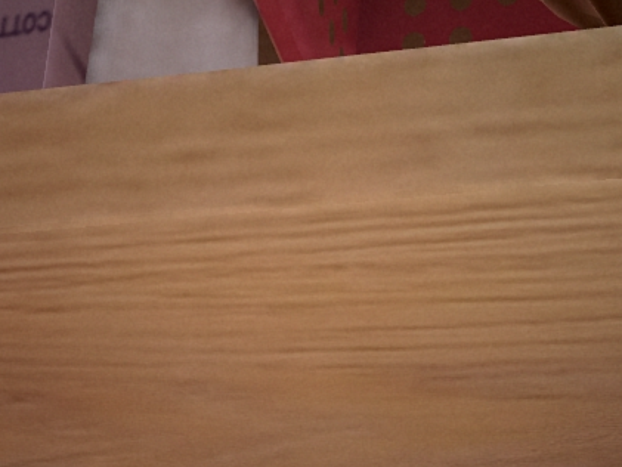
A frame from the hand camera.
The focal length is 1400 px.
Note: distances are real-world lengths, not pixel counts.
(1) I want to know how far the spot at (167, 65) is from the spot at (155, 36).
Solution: 0.010 m
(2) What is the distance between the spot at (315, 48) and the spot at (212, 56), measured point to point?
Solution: 0.039 m
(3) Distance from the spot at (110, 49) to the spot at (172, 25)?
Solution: 0.018 m
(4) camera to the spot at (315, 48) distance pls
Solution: 0.391 m
